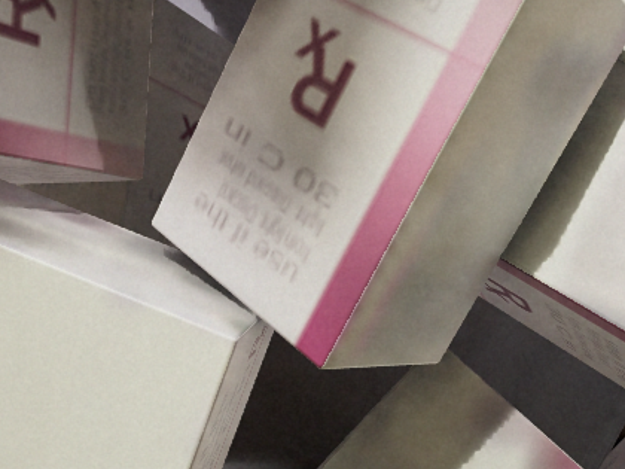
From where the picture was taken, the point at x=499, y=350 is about 353 mm away.
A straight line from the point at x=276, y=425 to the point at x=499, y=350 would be 100 mm long.
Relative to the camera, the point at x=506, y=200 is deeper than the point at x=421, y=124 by 33 mm.
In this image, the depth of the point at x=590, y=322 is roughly 224 mm.
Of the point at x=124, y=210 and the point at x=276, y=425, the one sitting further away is the point at x=276, y=425.
